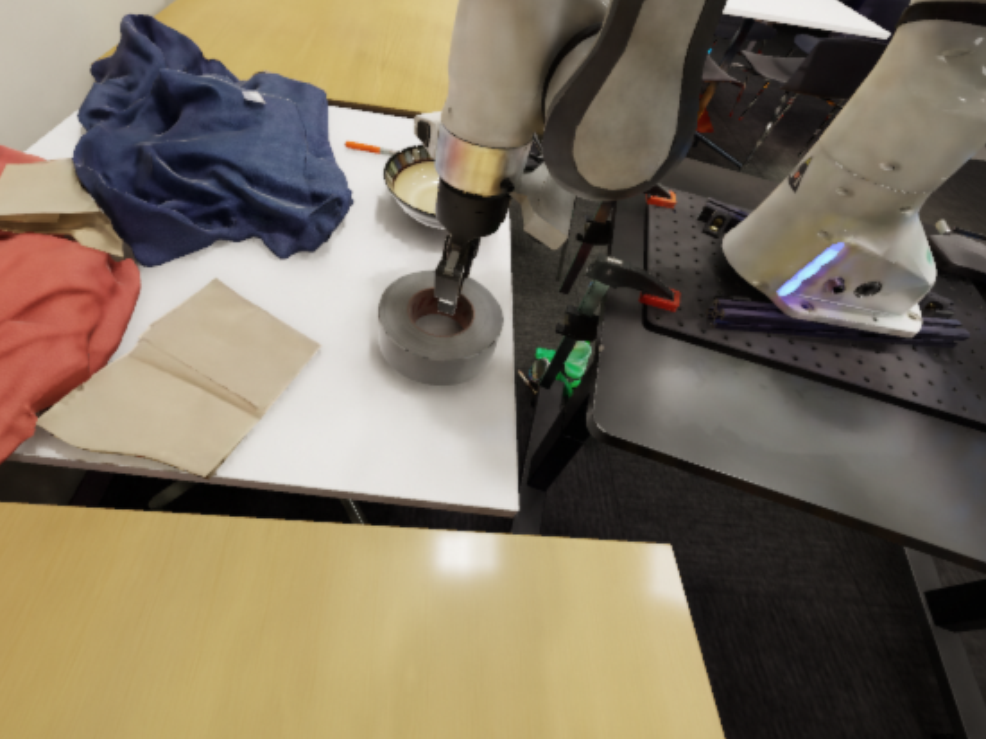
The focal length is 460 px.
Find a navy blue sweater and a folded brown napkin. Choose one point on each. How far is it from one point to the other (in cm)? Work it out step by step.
Navy blue sweater: pixel (212, 133), depth ≈ 71.4 cm
Folded brown napkin: pixel (185, 382), depth ≈ 48.6 cm
Difference across the image ≈ 37.3 cm
Depth difference = 71.4 - 48.6 = 22.8 cm
Distance = √(difference across the image² + depth difference²) = √(37.3² + 22.8²) = 43.7 cm
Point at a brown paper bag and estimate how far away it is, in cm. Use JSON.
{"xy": [38, 199], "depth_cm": 53.5}
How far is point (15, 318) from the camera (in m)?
0.42
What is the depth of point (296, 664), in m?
0.33
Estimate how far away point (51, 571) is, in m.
0.35
